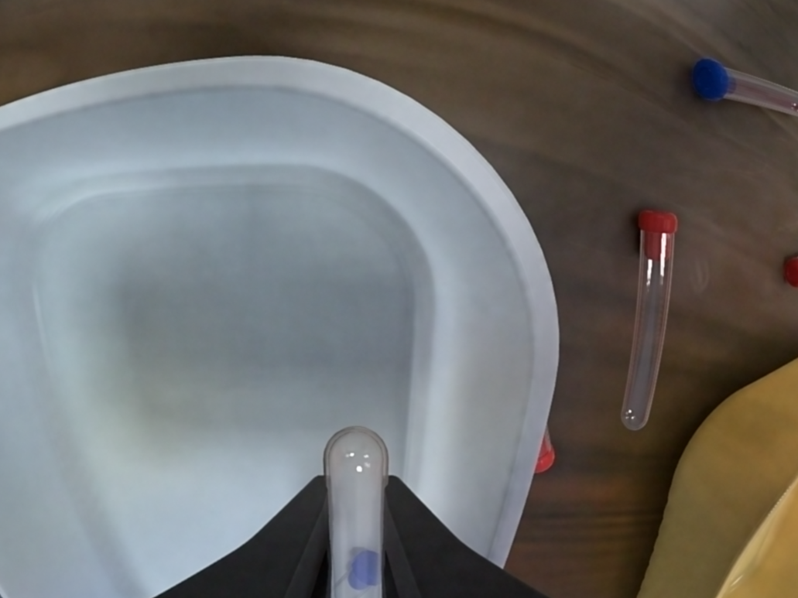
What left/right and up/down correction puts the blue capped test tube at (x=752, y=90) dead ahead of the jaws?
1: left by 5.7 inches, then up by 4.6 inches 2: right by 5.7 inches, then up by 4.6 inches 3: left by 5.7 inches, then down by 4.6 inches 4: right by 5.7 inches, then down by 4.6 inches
2
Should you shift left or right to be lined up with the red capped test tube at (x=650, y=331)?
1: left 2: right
2
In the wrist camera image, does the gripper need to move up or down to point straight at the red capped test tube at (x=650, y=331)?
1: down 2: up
2
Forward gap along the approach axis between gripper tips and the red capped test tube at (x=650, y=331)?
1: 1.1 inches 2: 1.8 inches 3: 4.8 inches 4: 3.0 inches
2
